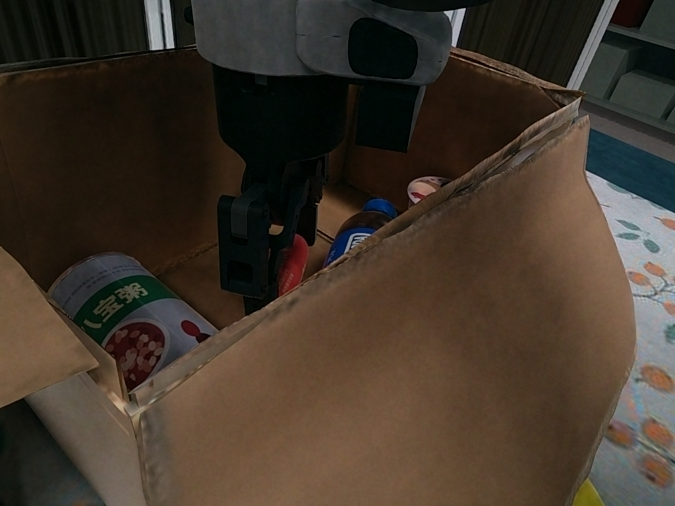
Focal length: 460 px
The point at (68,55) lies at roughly 90.8 centimeters from the camera.
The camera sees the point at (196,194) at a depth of 34.7 centimeters.
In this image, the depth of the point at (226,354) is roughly 11.6 centimeters.
